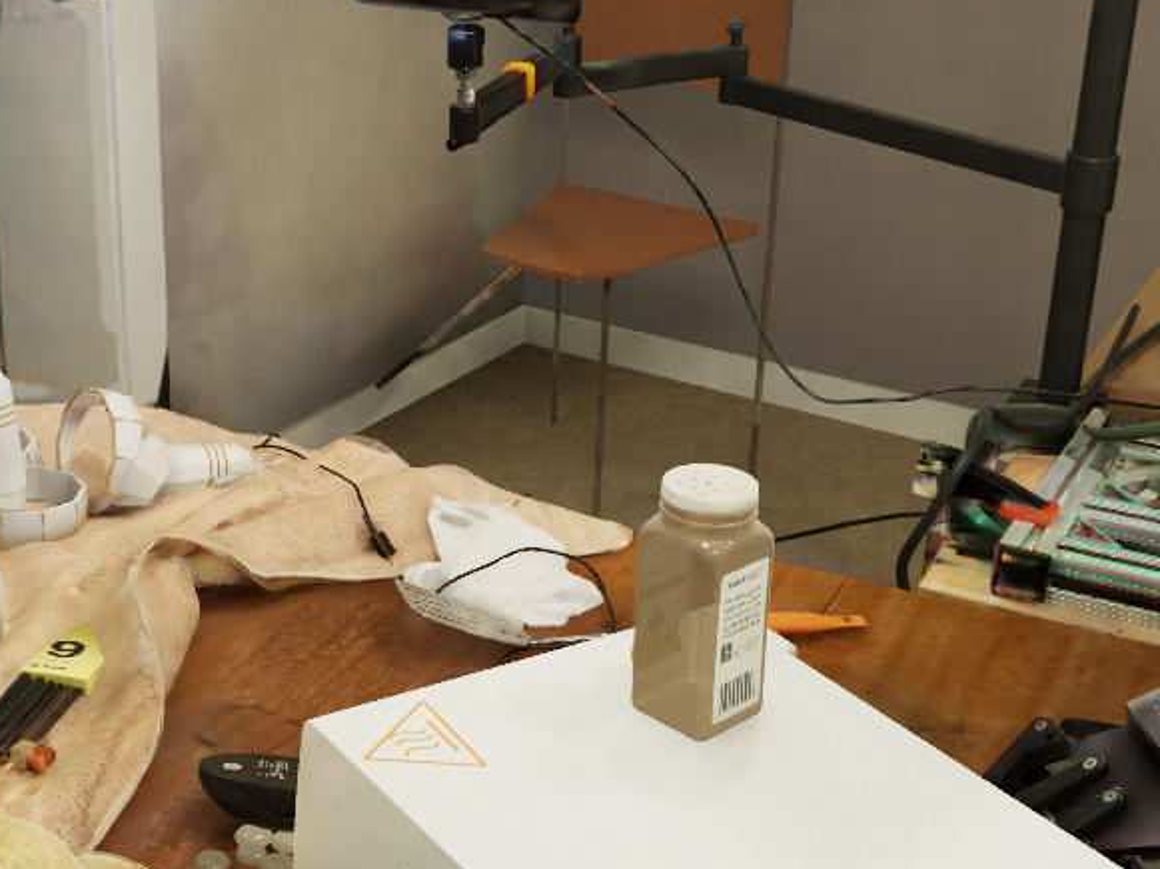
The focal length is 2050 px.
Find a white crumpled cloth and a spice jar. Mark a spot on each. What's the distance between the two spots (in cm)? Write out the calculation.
White crumpled cloth: at (554, 598), depth ≈ 138.0 cm
Spice jar: at (703, 580), depth ≈ 81.0 cm
Offset across the image ≈ 5.6 cm
Depth offset = 138.0 − 81.0 = 57.0 cm
Distance = √(offset across the image² + depth offset²) = √(5.6² + 57.0²) = 57.3 cm
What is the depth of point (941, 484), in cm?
149.3
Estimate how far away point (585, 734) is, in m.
0.84
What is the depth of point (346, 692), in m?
1.27
